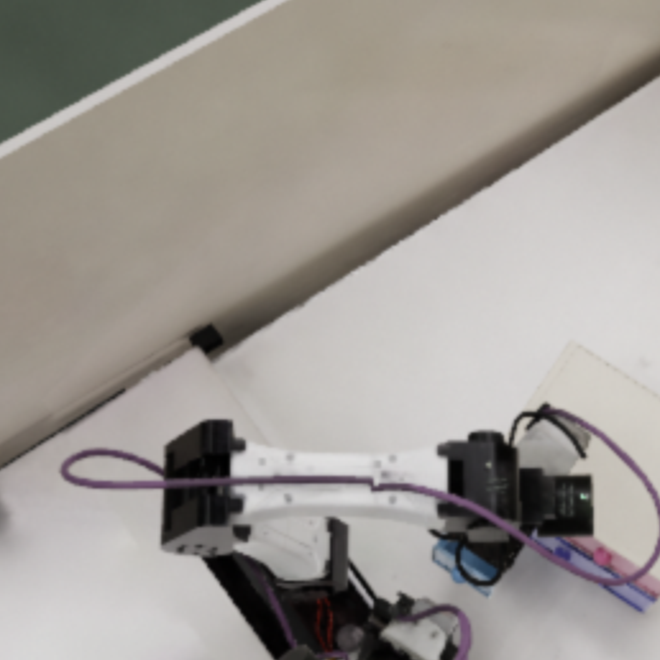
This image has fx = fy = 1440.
- Tell me how far into the scene point (x=341, y=484) sits, measured from the camera. Use centimeters. Roughly is fine. Write numbers in words.
- One hundred nineteen centimetres.
- In the actual world, point (x=313, y=418) is how far from point (x=431, y=331)? Use centimeters. Roughly is fine. Write numbers in words.
- Seventeen centimetres.
- Has point (x=431, y=331) got more than 100 centimetres of space between it and the camera? (yes/no)
- Yes.
- So which is further, point (x=543, y=464) or point (x=482, y=408)?
- Point (x=482, y=408).
- How far is point (x=313, y=418) from me, looking through this camera? Use centimeters. Roughly is fine. Write numbers in words.
- One hundred sixty-eight centimetres.
- Let me check the distance from point (x=195, y=402) to point (x=341, y=484). Use centimeters. Roughly is fine. Write numbers in words.
- Fifty-two centimetres.
- Of point (x=349, y=507) and point (x=195, y=402), which sits deeper in the scene?
- Point (x=195, y=402).
- need distance point (x=482, y=408) to point (x=543, y=464)
Use centimeters. Roughly is fine. Write numbers in words.
- Thirty-one centimetres.
